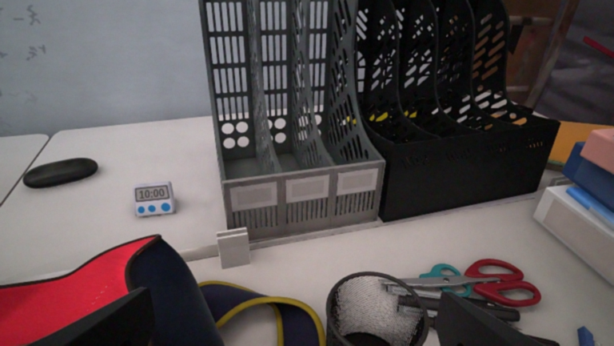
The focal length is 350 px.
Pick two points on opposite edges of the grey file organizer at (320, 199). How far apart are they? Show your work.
Physical size ≈ 27.4 cm
Edges: (213, 123), (357, 102)
Size in pixels = √((357 - 213)² + (123 - 102)²) = 146 px
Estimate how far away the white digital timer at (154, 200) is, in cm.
56.9
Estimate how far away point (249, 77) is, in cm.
64.4
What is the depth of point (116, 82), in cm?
81.7
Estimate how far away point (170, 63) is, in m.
0.832
